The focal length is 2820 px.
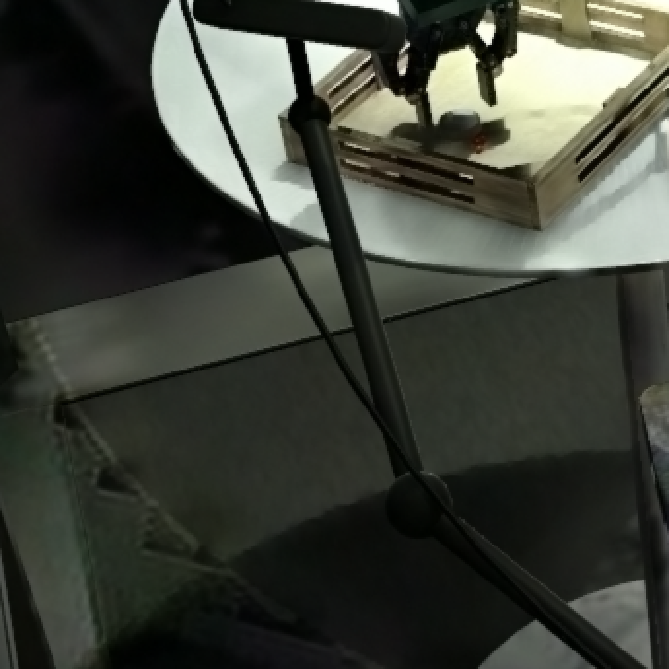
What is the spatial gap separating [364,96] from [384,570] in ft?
3.89

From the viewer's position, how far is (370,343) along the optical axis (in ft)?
6.70

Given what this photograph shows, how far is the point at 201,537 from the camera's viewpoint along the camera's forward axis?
3819 mm

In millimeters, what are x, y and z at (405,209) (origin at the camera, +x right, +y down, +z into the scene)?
(63, -111, 2503)

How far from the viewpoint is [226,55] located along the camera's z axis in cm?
276.7

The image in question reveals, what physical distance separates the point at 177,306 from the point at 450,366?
17.97 inches

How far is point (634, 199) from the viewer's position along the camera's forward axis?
2.46 meters

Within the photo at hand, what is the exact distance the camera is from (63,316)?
4.25 m

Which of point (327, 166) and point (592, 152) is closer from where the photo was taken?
point (327, 166)

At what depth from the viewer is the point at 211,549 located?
3798mm

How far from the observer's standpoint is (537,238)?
7.989 feet

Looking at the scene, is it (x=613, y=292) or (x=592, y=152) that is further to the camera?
(x=613, y=292)

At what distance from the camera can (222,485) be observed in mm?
3898

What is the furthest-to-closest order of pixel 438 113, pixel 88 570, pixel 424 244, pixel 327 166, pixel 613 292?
pixel 613 292
pixel 88 570
pixel 438 113
pixel 424 244
pixel 327 166

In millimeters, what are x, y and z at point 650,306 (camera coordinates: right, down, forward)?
(331, -29, 2945)

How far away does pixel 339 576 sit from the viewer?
3.71 meters

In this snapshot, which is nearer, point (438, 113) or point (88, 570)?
point (438, 113)

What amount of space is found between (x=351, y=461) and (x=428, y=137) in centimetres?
135.4

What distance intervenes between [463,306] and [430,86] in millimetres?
1484

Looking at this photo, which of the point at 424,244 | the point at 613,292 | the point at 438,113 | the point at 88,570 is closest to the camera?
the point at 424,244

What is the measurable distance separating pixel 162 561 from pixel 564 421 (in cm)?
58.5

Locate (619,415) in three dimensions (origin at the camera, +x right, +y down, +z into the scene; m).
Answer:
(0.392, 0.111, 3.874)

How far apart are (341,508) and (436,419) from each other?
0.21 meters
